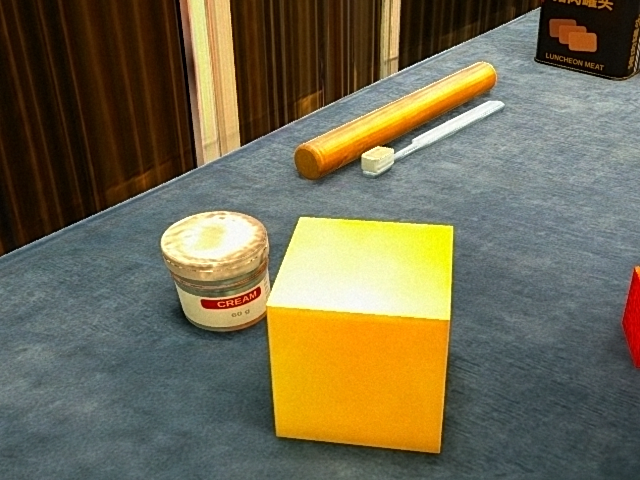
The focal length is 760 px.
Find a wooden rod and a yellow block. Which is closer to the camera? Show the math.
Wooden rod: pixel (462, 87), depth ~ 63.2 cm
Yellow block: pixel (358, 275), depth ~ 30.2 cm
Compare the depths: 30.2 < 63.2
Closer to the camera: yellow block
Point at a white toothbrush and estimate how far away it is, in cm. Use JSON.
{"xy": [383, 157], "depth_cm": 52.8}
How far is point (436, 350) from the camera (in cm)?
28.5
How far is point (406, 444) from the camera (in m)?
0.312
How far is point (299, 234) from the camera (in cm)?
33.2
